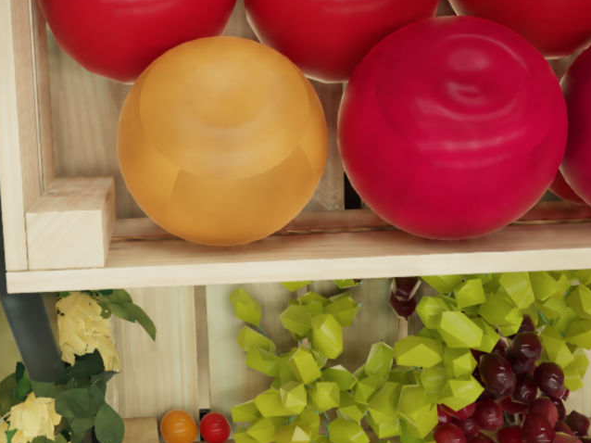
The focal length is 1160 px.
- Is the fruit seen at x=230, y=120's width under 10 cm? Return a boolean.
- True
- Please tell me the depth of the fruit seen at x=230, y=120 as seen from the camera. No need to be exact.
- Approximately 41 cm
